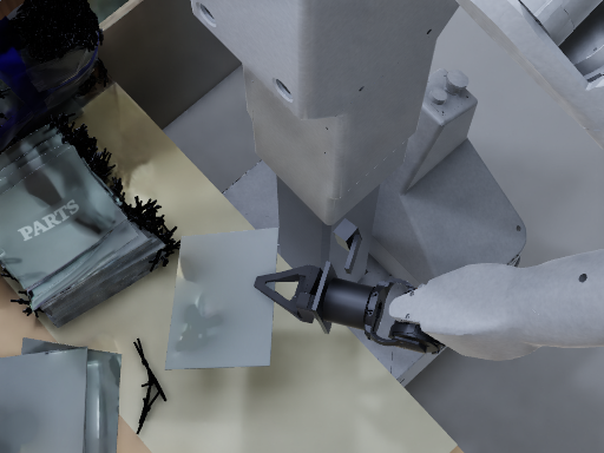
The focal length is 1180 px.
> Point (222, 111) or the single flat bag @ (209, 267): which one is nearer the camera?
The single flat bag @ (209, 267).
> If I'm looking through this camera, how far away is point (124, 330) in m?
1.70 m.
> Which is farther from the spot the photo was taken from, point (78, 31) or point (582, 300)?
Point (78, 31).
